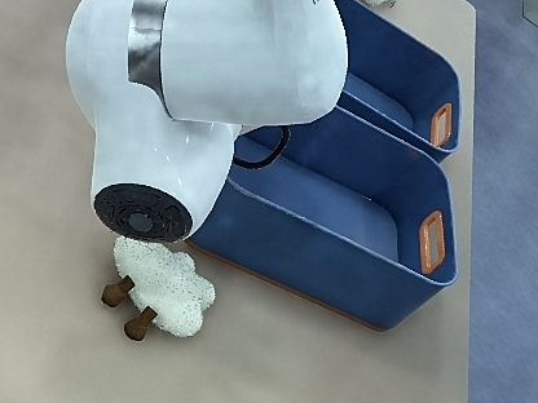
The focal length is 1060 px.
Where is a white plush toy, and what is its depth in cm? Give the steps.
Location: (188, 296)
Endpoints: (114, 284), (209, 306)
Apparent span = √((209 − 114)² + (306 − 284)²) = 98 px
True span ≈ 8.7 cm
Depth = focal length × true span / apparent span = 1060 × 8.7 / 98 = 94.1 cm
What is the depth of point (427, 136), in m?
1.306
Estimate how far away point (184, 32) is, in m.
0.666
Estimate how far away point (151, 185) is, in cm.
70.0
